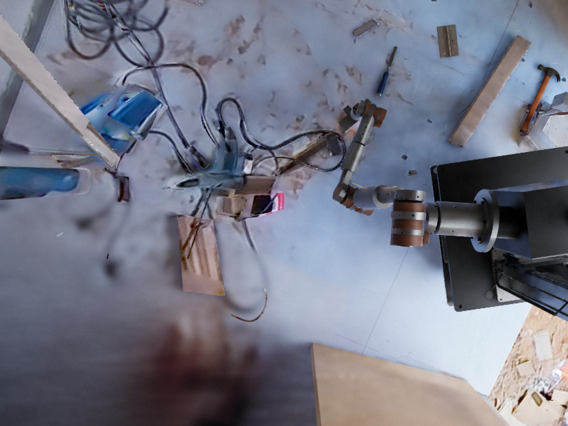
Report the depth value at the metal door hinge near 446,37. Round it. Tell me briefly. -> The camera is separated from the metal door hinge near 446,37 by 2.2 metres.
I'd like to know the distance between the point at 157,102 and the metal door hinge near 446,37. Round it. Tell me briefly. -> The point at 157,102 and the metal door hinge near 446,37 are 1.2 metres apart.
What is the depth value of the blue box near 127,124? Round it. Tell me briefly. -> In camera coordinates, the blue box near 127,124 has a depth of 2.1 metres.
